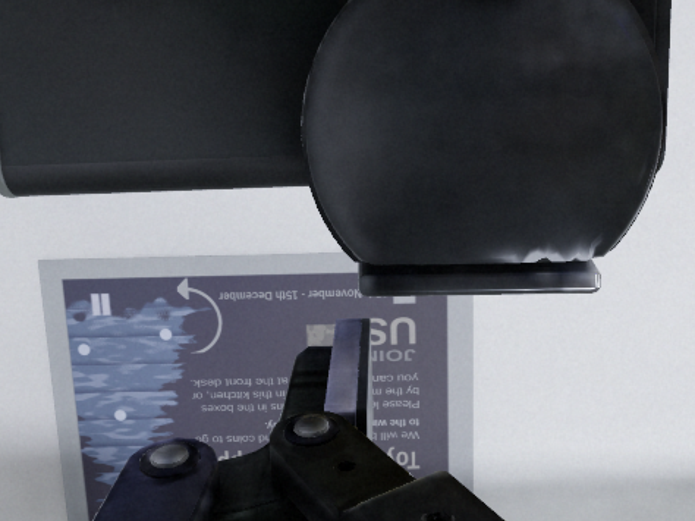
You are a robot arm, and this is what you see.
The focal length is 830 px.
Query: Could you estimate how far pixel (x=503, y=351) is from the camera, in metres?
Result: 0.61 metres.
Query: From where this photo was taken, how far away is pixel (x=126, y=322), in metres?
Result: 0.62 metres.
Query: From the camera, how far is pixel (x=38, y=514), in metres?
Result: 0.66 metres.
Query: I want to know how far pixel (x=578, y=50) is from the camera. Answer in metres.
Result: 0.16 metres.
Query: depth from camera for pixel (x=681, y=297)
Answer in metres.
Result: 0.60 metres.
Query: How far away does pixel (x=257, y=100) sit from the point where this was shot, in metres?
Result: 0.21 metres.
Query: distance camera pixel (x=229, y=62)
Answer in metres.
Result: 0.21 metres.
